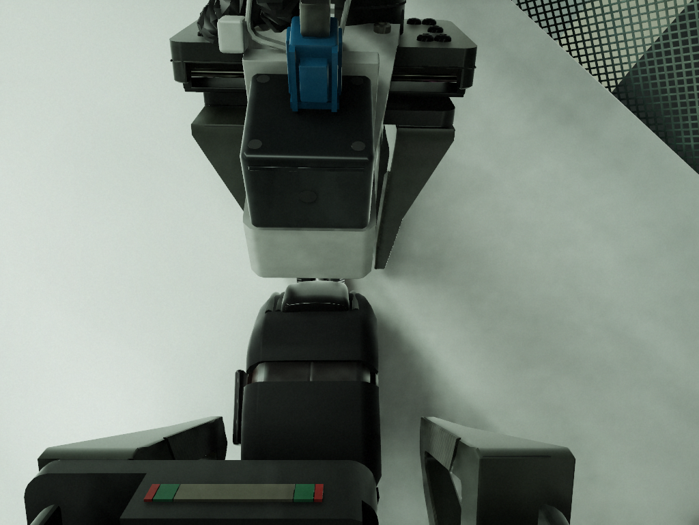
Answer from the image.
| foreground pick, the point at 386,390 vs the chair seen at 657,75 | point at 386,390 |
| measured depth of the point at 629,367 (cm) | 26.7 |
| farther from lens, the point at 271,128 or the point at 388,39 | point at 388,39 |
| distance the point at 629,367 to the chair seen at 657,75 (cm) | 17.0 |
